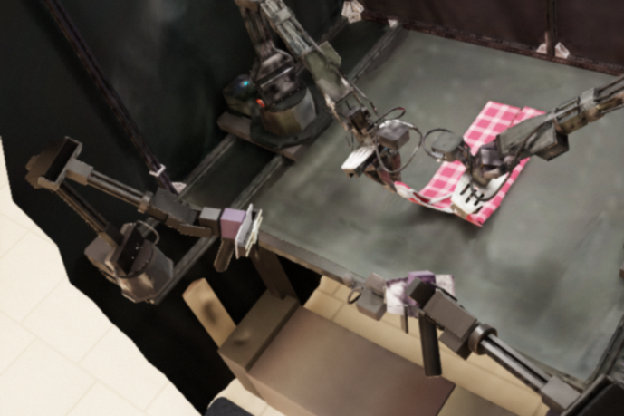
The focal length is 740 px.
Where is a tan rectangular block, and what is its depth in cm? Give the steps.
Location: (201, 301)
Edges: (198, 319), (221, 303)
Span in the image = √((221 − 198)² + (319 − 303)²) = 28 px
Physical span ≈ 7.9 cm
Depth = focal length × physical span ÷ span in the image = 740 × 7.9 ÷ 28 = 208.8 cm
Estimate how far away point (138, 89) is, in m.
1.57
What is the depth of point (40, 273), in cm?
280.0
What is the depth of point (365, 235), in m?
1.55
